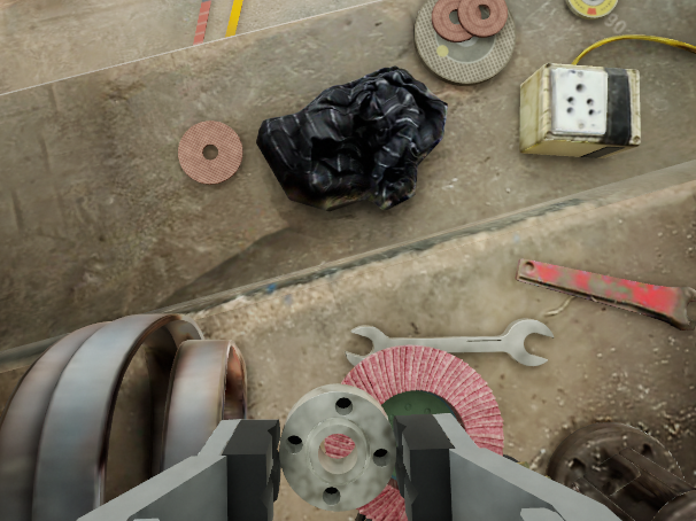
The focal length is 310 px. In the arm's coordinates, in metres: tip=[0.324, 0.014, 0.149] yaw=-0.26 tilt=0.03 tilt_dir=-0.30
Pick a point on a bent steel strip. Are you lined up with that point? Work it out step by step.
Bent steel strip: at (74, 415)
Spot straight below the gripper: (327, 316)
Gap right in the image ≈ -0.109 m
Gap up in the image ≈ -0.014 m
Image right, in the arm's axes = (cos(yaw), sin(yaw)) = (cos(-0.26), sin(-0.26)) = (0.966, -0.257)
Image up, in the arm's axes = (-sin(yaw), cos(yaw)) = (0.257, 0.966)
Move = gap right × image right + gap up × image up = -0.109 × (0.966, -0.257) + (-0.014) × (0.257, 0.966) = (-0.109, 0.014) m
Goal = tip + move = (0.324, 0.014) + (-0.109, 0.014) = (0.215, 0.028) m
Distance to move = √((-0.109)² + 0.014²) = 0.110 m
Lined up (within 0.02 m)? 0.110 ≥ 0.02, so no
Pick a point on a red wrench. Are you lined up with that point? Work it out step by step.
Red wrench: at (674, 315)
Spot straight below the gripper: (327, 316)
Gap right in the image ≈ 0.292 m
Gap up in the image ≈ -0.007 m
Image right, in the arm's axes = (cos(yaw), sin(yaw)) = (cos(-0.26), sin(-0.26)) = (0.966, -0.257)
Image up, in the arm's axes = (-sin(yaw), cos(yaw)) = (0.257, 0.966)
Move = gap right × image right + gap up × image up = 0.292 × (0.966, -0.257) + (-0.007) × (0.257, 0.966) = (0.280, -0.082) m
Goal = tip + move = (0.324, 0.014) + (0.280, -0.082) = (0.604, -0.068) m
Distance to move = √(0.280² + (-0.082)²) = 0.292 m
Lined up (within 0.02 m)? 0.292 ≥ 0.02, so no
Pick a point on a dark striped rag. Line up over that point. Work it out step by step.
Dark striped rag: at (372, 161)
Spot straight below the gripper: (327, 316)
Gap right in the image ≈ 0.043 m
Gap up in the image ≈ 0.133 m
Image right, in the arm's axes = (cos(yaw), sin(yaw)) = (cos(-0.26), sin(-0.26)) = (0.966, -0.257)
Image up, in the arm's axes = (-sin(yaw), cos(yaw)) = (0.257, 0.966)
Move = gap right × image right + gap up × image up = 0.043 × (0.966, -0.257) + 0.133 × (0.257, 0.966) = (0.076, 0.117) m
Goal = tip + move = (0.324, 0.014) + (0.076, 0.117) = (0.400, 0.131) m
Distance to move = √(0.076² + 0.117²) = 0.140 m
Lined up to begin with (within 0.02 m)? 0.140 ≥ 0.02, so no
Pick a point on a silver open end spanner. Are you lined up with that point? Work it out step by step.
Silver open end spanner: at (511, 337)
Spot straight below the gripper: (327, 316)
Gap right in the image ≈ 0.150 m
Gap up in the image ≈ -0.021 m
Image right, in the arm's axes = (cos(yaw), sin(yaw)) = (cos(-0.26), sin(-0.26)) = (0.966, -0.257)
Image up, in the arm's axes = (-sin(yaw), cos(yaw)) = (0.257, 0.966)
Move = gap right × image right + gap up × image up = 0.150 × (0.966, -0.257) + (-0.021) × (0.257, 0.966) = (0.140, -0.059) m
Goal = tip + move = (0.324, 0.014) + (0.140, -0.059) = (0.464, -0.045) m
Distance to move = √(0.140² + (-0.059)²) = 0.152 m
Lined up (within 0.02 m)? 0.152 ≥ 0.02, so no
